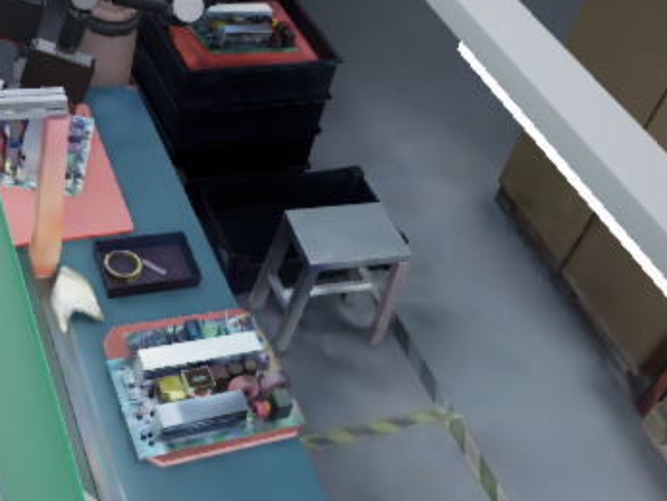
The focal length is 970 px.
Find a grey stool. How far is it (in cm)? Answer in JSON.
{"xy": [326, 230], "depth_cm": 281.7}
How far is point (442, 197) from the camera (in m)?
3.731
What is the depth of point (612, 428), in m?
3.052
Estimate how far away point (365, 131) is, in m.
3.938
